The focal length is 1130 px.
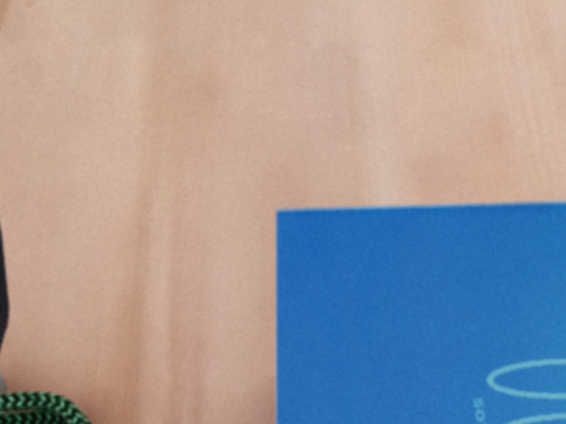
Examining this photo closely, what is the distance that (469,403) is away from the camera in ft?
0.704

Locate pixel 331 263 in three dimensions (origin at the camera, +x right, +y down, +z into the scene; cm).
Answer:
(1.0, 1.1, 23.8)

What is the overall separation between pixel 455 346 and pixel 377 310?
0.69 inches

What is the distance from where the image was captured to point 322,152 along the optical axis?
348mm

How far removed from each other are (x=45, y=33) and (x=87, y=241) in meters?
0.094

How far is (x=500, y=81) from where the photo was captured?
0.365 m

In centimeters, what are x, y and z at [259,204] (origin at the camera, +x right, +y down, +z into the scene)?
(-0.7, -0.2, 33.5)

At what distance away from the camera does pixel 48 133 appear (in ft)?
1.173

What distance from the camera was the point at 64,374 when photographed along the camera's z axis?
30.0 cm

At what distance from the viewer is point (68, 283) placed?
31.9 cm

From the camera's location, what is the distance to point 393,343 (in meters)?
0.224

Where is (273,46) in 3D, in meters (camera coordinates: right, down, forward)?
(-0.003, -0.056, 0.380)

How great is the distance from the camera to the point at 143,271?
321 mm

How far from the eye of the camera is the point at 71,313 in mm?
313

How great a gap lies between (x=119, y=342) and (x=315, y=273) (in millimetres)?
89
